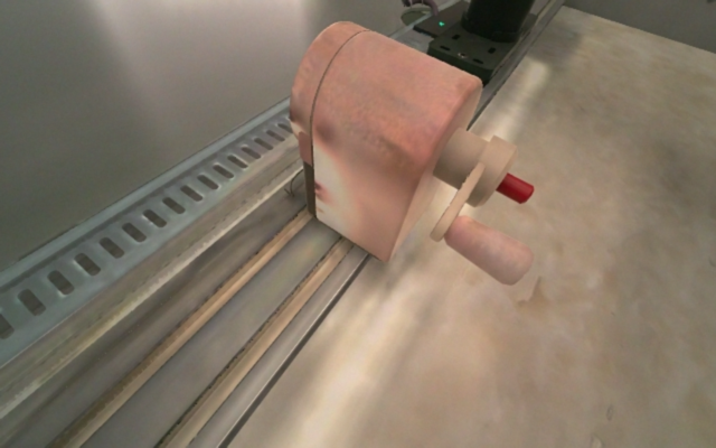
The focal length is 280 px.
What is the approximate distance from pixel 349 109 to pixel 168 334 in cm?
12.2

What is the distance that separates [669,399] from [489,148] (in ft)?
0.477

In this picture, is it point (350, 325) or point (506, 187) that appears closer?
point (506, 187)

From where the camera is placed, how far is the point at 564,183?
0.206m

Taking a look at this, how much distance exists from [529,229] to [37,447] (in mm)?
245

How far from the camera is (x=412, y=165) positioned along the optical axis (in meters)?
0.096

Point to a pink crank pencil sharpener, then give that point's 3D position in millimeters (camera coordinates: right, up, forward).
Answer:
[384, 108], at (9, 39, 95)

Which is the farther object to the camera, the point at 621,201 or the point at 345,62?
the point at 621,201

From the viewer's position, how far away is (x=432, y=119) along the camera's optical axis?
0.297ft

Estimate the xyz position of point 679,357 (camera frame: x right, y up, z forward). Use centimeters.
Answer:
(15.9, -6.6, 14.0)

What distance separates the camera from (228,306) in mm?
132

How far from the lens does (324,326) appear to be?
131mm

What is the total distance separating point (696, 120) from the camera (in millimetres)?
279

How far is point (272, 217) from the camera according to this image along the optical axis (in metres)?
0.163

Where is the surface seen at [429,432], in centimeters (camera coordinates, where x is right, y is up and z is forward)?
(2.8, -8.3, 11.2)

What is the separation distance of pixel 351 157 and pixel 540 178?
0.547ft

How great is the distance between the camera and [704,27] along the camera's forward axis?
43.5 cm
